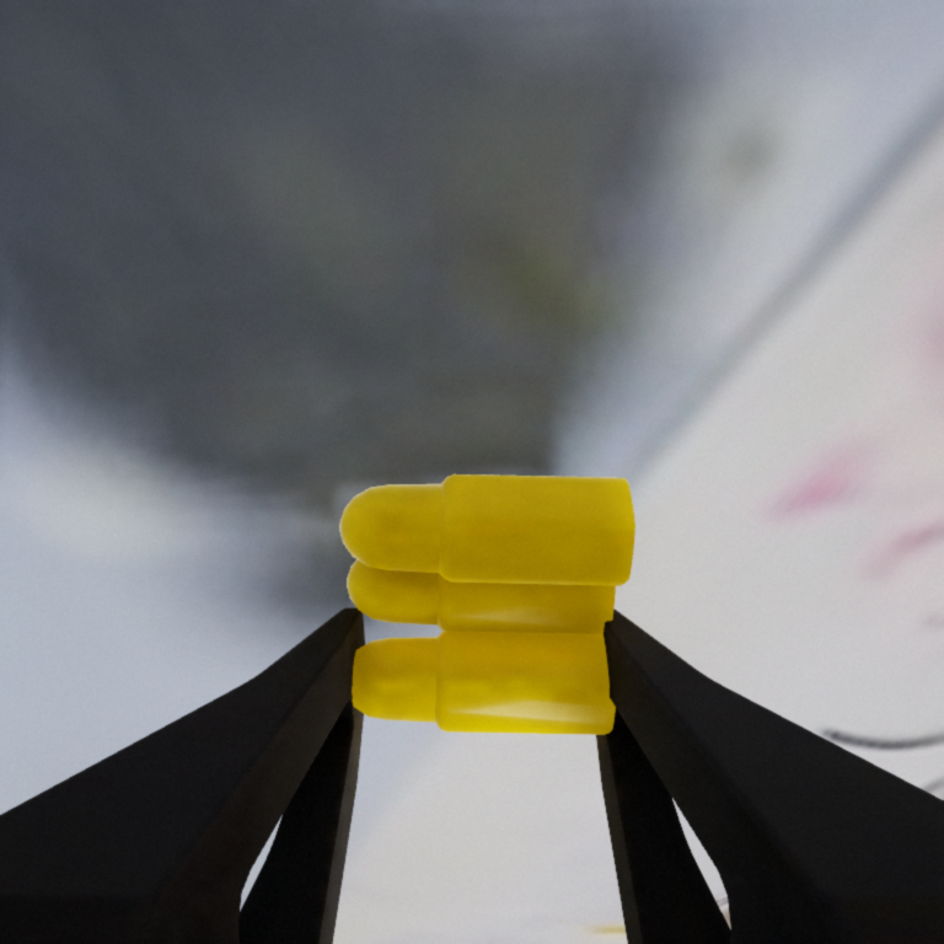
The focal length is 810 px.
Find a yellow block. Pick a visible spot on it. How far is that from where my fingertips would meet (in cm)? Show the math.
Where the fingertips would meet: at (478, 640), depth ≈ 12.9 cm
Yellow block: at (516, 577), depth ≈ 10.6 cm
Ahead = object depth − fingertip depth = 10.6 − 12.9 = -2.3 cm
Right of the fingertips ≈ 0.5 cm
Down from the fingertips ≈ -1.3 cm
Distance = √(ahead² + right² + down²) = √((-2.3)² + 0.5² + (-1.3)²) = 2.7 cm
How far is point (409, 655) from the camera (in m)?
0.12
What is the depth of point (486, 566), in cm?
10.5
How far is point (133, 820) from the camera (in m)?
0.06
